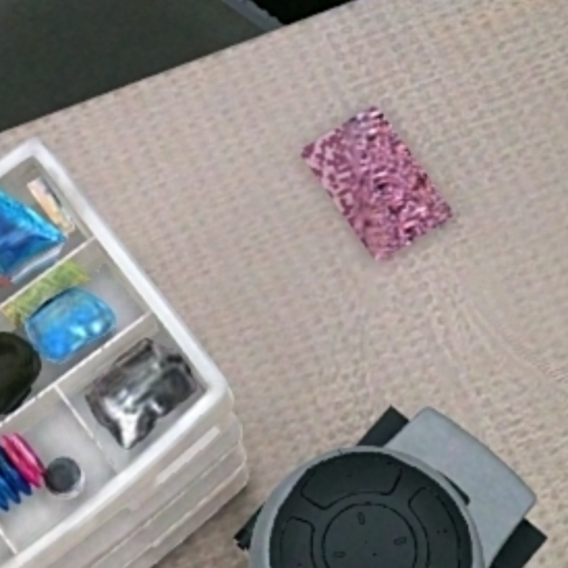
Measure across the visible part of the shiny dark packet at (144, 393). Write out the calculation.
Physical span ~ 3.6 cm
Edge pixels: (114, 360), (165, 416)
Span in pixels = sqrt((165 - 114)**2 + (416 - 360)**2) = 76 px
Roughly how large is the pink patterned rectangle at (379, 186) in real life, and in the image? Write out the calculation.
Physical span ~ 8.8 cm
Edge pixels: (337, 126), (416, 239)
Span in pixels = sqrt((416 - 337)**2 + (239 - 126)**2) = 138 px
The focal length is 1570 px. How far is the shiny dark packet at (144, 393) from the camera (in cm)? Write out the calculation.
Depth = focal length * physical span / span in pixels = 1570 * 3.6 / 76 = 74.4 cm
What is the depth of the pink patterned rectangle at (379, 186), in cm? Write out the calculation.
Depth = focal length * physical span / span in pixels = 1570 * 8.8 / 138 = 100.1 cm
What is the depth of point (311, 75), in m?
1.004
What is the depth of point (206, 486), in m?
0.853
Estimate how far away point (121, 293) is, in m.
0.770
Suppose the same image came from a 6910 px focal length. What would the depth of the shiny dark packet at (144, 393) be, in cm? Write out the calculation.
Depth = focal length * physical span / span in pixels = 6910 * 3.6 / 76 = 327.3 cm
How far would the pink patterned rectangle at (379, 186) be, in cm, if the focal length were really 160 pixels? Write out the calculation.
Depth = focal length * physical span / span in pixels = 160 * 8.8 / 138 = 10.2 cm
